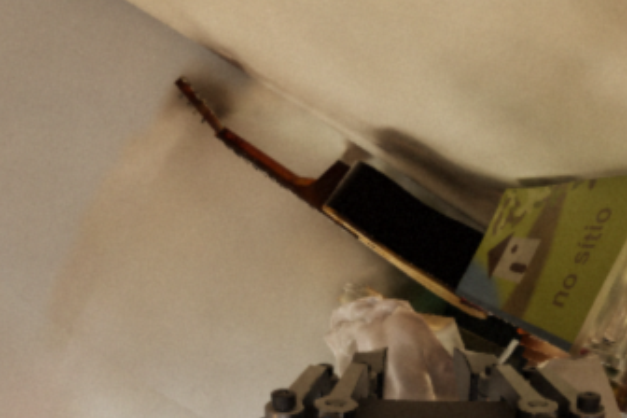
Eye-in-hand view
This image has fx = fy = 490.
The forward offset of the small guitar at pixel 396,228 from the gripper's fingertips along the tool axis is 12.1 in.
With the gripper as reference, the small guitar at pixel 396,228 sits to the left.
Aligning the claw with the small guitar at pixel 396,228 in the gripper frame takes 0.6 in to the left and 2.0 in up.
